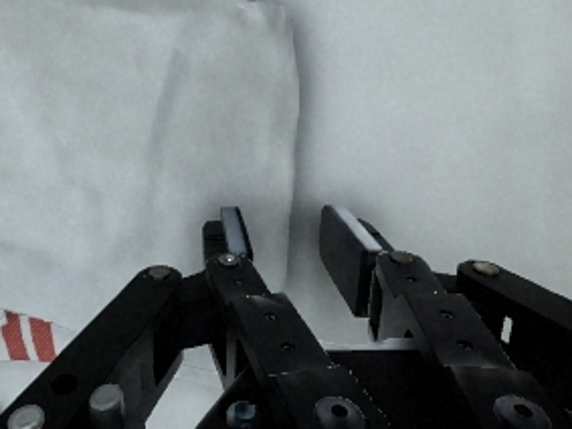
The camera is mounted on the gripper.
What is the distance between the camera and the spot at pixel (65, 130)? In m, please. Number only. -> 0.154
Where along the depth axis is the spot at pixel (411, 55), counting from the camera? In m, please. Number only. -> 0.158
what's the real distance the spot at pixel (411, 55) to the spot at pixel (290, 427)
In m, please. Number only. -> 0.126
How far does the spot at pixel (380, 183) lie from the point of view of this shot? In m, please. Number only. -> 0.175
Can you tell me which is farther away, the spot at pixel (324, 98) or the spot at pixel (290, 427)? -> spot at pixel (324, 98)
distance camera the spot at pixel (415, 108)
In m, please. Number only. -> 0.165
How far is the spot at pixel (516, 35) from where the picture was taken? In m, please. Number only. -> 0.158
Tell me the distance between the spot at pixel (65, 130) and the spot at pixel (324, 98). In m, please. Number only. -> 0.095
